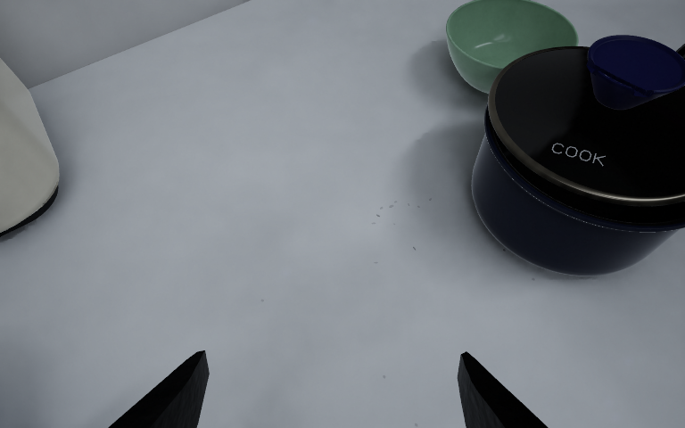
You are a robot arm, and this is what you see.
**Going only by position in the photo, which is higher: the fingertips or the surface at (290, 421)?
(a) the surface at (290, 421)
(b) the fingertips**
b

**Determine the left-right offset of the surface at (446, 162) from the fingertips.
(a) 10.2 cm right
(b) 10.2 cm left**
a

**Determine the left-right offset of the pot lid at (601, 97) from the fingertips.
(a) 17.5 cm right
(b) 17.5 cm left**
a

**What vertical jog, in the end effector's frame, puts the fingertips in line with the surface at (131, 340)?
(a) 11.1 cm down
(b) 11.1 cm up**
a

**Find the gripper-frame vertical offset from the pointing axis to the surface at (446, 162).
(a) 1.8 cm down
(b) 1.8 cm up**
a

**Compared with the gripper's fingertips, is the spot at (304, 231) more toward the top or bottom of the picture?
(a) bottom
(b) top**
b

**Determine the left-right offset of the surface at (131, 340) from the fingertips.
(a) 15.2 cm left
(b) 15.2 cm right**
a

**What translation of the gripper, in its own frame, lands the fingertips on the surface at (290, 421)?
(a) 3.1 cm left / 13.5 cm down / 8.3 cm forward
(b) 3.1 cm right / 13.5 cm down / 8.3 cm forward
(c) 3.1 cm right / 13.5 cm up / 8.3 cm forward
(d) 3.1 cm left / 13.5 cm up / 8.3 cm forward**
a

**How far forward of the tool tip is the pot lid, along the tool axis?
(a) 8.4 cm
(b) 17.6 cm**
b

